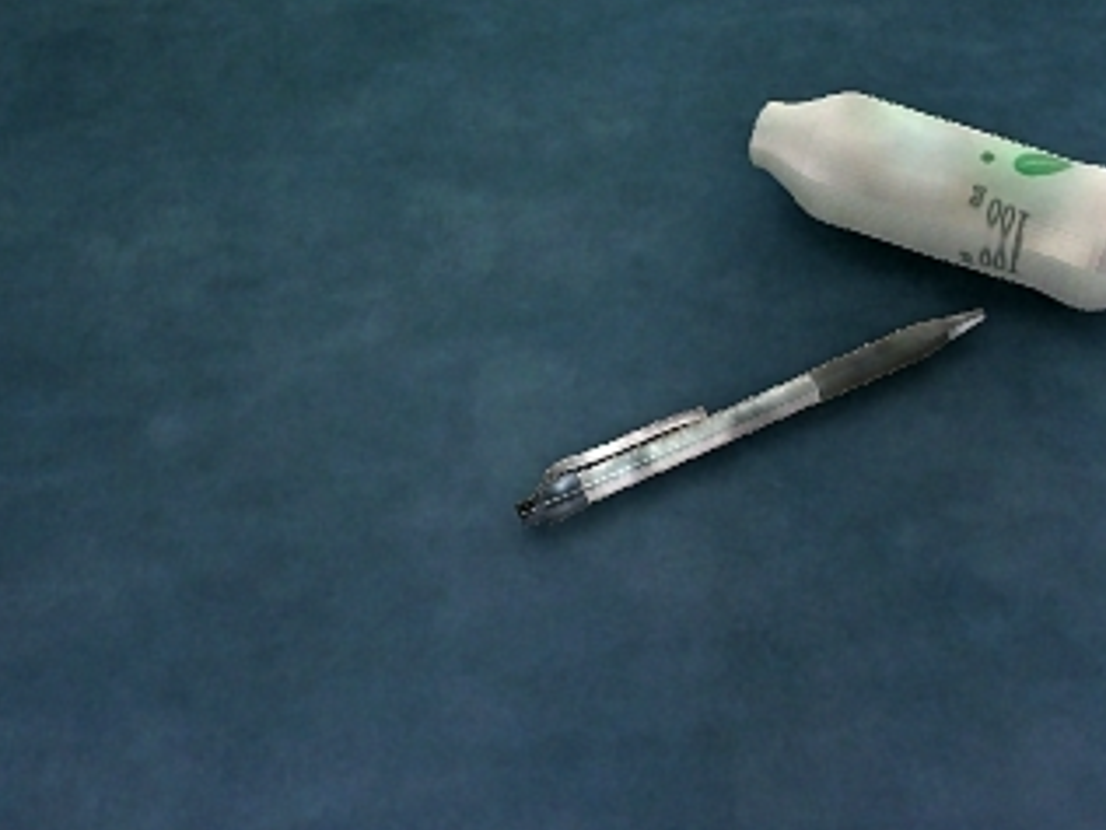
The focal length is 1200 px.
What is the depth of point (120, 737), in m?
0.298
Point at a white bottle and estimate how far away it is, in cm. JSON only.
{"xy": [992, 204], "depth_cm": 33.1}
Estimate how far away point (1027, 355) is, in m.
0.342
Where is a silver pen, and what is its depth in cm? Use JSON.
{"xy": [841, 379], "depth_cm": 33.3}
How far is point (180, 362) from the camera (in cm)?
36.8
